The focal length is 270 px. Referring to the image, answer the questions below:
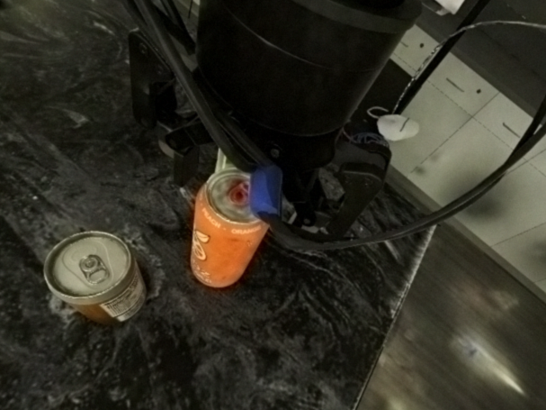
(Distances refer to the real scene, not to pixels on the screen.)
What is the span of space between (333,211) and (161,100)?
13.5 centimetres

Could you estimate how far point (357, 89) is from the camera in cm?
10.3

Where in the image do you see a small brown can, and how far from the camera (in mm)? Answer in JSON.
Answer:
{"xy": [86, 273], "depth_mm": 216}

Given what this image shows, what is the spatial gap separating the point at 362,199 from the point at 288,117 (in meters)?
0.067

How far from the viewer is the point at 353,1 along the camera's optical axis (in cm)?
7.9

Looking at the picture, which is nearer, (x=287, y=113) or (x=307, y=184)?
(x=287, y=113)

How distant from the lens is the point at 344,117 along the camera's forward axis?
117mm

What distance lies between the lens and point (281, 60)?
0.090 meters

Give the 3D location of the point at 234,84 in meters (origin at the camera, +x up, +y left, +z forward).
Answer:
(0.043, 0.012, 0.104)

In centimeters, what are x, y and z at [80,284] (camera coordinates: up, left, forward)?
(-5.9, 13.9, 21.2)

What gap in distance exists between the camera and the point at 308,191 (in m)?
0.170

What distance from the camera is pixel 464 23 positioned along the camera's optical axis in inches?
28.39

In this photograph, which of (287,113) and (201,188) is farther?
(201,188)

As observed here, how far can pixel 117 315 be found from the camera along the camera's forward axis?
263mm

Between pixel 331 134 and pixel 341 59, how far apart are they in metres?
0.046

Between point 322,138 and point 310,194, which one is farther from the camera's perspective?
point 310,194

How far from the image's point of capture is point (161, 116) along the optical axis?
18.5 centimetres

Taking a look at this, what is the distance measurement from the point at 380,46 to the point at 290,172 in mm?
73
